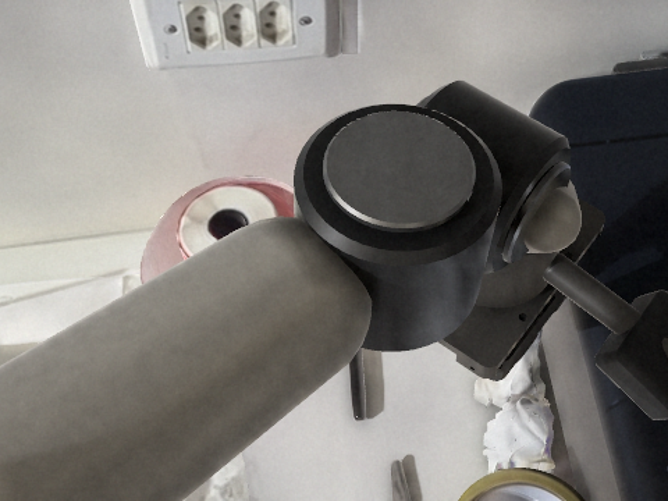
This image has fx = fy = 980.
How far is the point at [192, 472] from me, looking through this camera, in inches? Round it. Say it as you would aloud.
Ten inches

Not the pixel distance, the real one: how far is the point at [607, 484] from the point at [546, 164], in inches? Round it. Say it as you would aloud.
Eleven inches

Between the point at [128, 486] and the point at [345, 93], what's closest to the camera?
The point at [128, 486]

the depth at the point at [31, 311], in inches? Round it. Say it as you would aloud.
Thirty-one inches

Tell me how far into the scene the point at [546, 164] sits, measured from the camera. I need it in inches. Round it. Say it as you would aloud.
Thirteen inches

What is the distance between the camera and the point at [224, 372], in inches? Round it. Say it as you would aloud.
Ten inches

